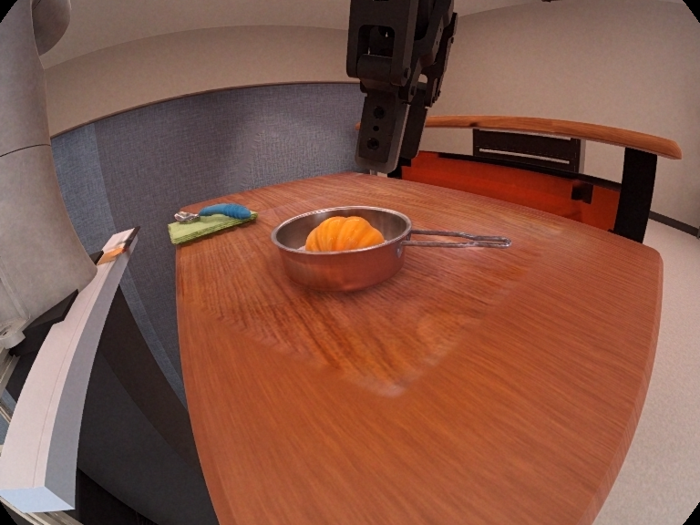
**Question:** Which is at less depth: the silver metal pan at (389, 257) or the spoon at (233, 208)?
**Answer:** The silver metal pan is nearer.

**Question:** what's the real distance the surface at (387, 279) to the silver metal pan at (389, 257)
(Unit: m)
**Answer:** About 0.015 m.

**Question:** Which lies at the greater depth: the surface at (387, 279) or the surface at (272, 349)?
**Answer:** The surface at (387, 279) sits farther back.

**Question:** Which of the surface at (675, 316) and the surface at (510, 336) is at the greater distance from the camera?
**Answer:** Looks like the surface at (675, 316).

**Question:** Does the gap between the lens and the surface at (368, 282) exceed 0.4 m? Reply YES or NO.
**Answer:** NO

